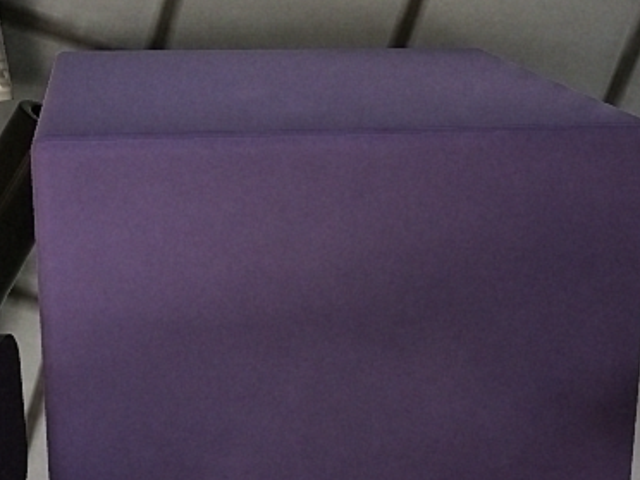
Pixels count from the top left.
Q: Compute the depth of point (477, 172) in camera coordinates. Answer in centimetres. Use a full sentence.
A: By my estimate, point (477, 172) is 13.3 cm from the camera.
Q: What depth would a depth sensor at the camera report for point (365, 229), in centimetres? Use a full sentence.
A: The z-distance from the camera to point (365, 229) is 13.3 cm.
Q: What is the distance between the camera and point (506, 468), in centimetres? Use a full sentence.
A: The distance from the camera to point (506, 468) is 14.5 cm.
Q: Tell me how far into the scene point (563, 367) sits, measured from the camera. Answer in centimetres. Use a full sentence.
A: The estimated depth of point (563, 367) from the camera is 14.2 cm.
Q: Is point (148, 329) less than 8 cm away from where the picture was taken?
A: No.
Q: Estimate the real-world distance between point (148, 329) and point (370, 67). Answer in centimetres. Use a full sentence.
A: The distance of point (148, 329) from point (370, 67) is about 6.2 cm.
